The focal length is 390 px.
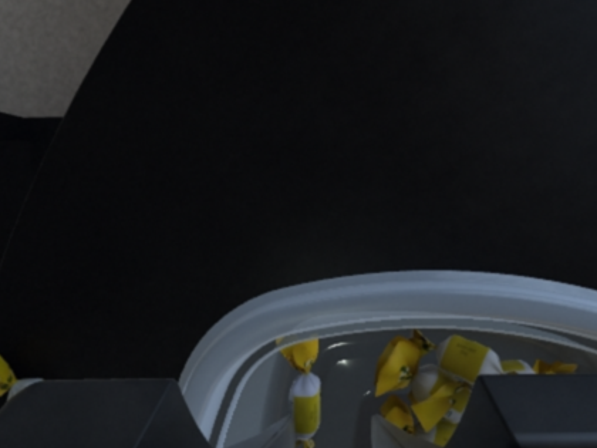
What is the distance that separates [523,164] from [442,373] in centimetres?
8.8

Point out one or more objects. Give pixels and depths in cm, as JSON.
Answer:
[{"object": "yellow wrapped candy", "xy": [306, 386], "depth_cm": 14.9}]

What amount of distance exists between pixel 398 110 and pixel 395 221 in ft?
0.14

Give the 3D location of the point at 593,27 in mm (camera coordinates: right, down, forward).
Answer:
(110, -73, 141)

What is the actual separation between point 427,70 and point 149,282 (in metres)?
0.14

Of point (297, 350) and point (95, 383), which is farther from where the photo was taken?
point (297, 350)

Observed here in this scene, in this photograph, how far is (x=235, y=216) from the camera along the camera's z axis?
163 millimetres

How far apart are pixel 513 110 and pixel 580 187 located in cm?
4.0

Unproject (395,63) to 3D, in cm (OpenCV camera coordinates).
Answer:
(3.8, -6.1, 15.0)

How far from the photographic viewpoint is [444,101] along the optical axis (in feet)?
0.49

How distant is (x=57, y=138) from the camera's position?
169mm

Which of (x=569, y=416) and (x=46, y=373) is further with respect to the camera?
(x=46, y=373)

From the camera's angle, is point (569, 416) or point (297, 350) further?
point (297, 350)

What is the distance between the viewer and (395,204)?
15.4cm

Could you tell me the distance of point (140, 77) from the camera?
6.42 inches

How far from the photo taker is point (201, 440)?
0.06m

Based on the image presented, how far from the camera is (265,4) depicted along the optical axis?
155 millimetres

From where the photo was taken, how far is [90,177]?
0.17 m
